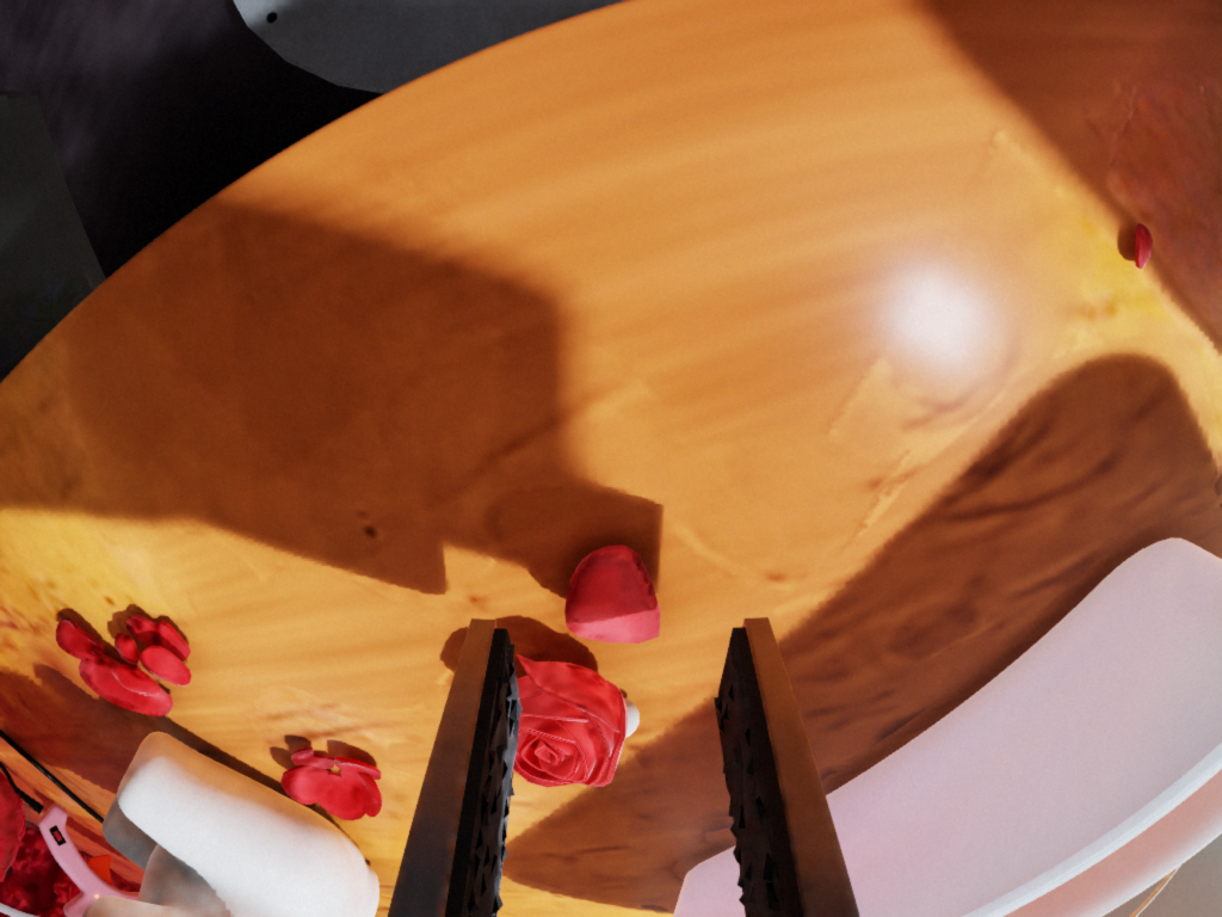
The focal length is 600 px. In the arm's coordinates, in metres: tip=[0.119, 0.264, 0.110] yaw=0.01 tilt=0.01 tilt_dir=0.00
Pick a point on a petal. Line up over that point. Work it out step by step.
Petal: pixel (605, 605)
Where the gripper would land: (617, 600)
Offset right in the picture ≈ -0.002 m
Offset up in the picture ≈ 0.000 m
Picture right, in the arm's axes = (cos(yaw), sin(yaw)) = (cos(0.01), sin(0.01)) = (1.000, 0.010)
Picture up, in the arm's axes = (-sin(yaw), cos(yaw)) = (-0.010, 1.000)
Move = offset right × picture right + offset up × picture up = -0.002 × (1.000, 0.010) + 0.000 × (-0.010, 1.000) = (-0.002, 0.000) m
Goal = tip + move = (0.119, 0.264) + (-0.002, 0.000) = (0.117, 0.264) m
Length of the move = √((-0.002)² + 0.000²) = 0.002 m
Lined up to begin with (within 0.02 m)? 0.002 < 0.02, so yes
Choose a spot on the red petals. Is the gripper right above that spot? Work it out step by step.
Red petals: pixel (308, 777)
Where the gripper would land: (617, 600)
Offset right in the picture ≈ -0.102 m
Offset up in the picture ≈ -0.093 m
Picture right, in the arm's axes = (cos(yaw), sin(yaw)) = (cos(0.01), sin(0.01)) = (1.000, 0.010)
Picture up, in the arm's axes = (-sin(yaw), cos(yaw)) = (-0.010, 1.000)
Move = offset right × picture right + offset up × picture up = -0.102 × (1.000, 0.010) + (-0.093) × (-0.010, 1.000) = (-0.101, -0.094) m
Goal = tip + move = (0.119, 0.264) + (-0.101, -0.094) = (0.018, 0.170) m
Length of the move = √((-0.101)² + (-0.094)²) = 0.138 m
Lined up (within 0.02 m)? 0.138 ≥ 0.02, so no
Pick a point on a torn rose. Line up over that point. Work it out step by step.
Torn rose: pixel (168, 654)
Where the gripper would land: (617, 600)
Offset right in the picture ≈ -0.123 m
Offset up in the picture ≈ -0.030 m
Picture right, in the arm's axes = (cos(yaw), sin(yaw)) = (cos(0.01), sin(0.01)) = (1.000, 0.010)
Picture up, in the arm's axes = (-sin(yaw), cos(yaw)) = (-0.010, 1.000)
Move = offset right × picture right + offset up × picture up = -0.123 × (1.000, 0.010) + (-0.030) × (-0.010, 1.000) = (-0.123, -0.031) m
Goal = tip + move = (0.119, 0.264) + (-0.123, -0.031) = (-0.004, 0.233) m
Length of the move = √((-0.123)² + (-0.031)²) = 0.127 m
Lined up to begin with (within 0.02 m)? 0.127 ≥ 0.02, so no
